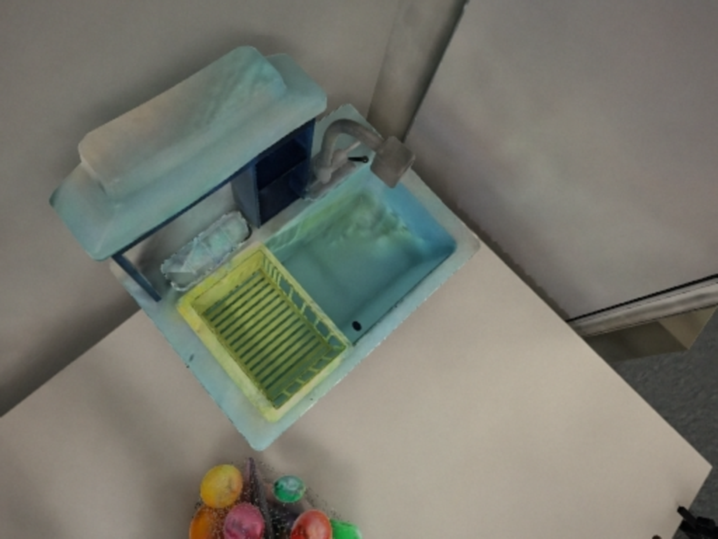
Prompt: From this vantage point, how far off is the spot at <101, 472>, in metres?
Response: Approximately 0.579 metres.

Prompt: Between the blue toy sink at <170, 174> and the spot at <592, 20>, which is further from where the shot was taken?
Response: The spot at <592, 20>.

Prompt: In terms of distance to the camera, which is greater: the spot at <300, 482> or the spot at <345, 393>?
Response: The spot at <345, 393> is deeper.

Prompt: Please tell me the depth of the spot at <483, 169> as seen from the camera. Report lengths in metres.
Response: 0.756 metres.

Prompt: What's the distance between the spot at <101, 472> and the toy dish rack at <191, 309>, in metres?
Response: Approximately 0.238 metres.

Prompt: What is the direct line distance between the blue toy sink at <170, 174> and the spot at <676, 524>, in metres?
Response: The distance is about 0.828 metres.

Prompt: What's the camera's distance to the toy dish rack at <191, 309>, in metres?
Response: Somewhere near 0.553 metres.

